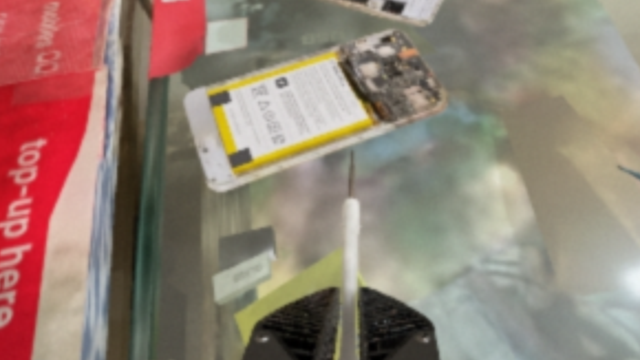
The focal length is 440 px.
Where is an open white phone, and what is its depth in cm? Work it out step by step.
Location: (292, 129)
Opposite edges: (221, 137), (425, 63)
Apparent size = sqrt((425 - 221)^2 + (137 - 63)^2) = 217 px
Real size: about 13.9 cm
Distance = focal length * real size / apparent size = 440 * 13.9 / 217 = 28.2 cm
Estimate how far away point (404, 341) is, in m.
0.152
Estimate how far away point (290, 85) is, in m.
0.285
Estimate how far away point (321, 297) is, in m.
0.189
